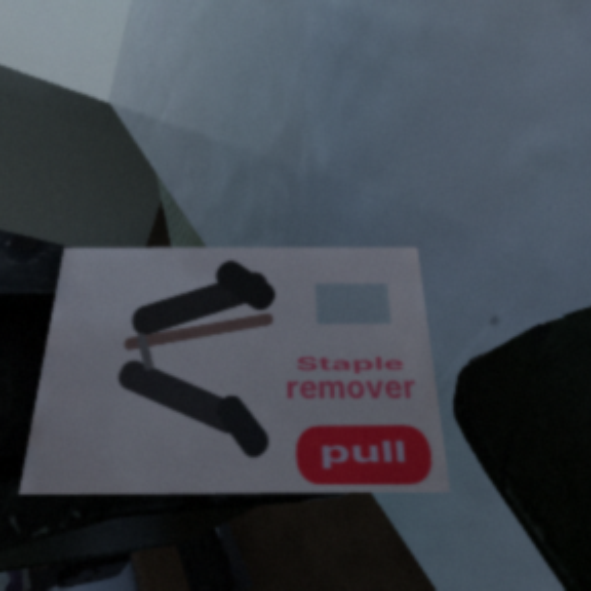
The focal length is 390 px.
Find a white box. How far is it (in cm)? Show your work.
Pixel: (337, 380)
Edge pixels: (41, 371), (432, 371)
Apparent size = 432 - 41 = 391 px
Real size: about 5.8 cm
Distance from the camera = focal length * real size / apparent size = 390 * 5.8 / 391 = 5.8 cm
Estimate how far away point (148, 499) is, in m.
0.078
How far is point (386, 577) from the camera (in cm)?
91.9
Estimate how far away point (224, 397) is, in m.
0.057
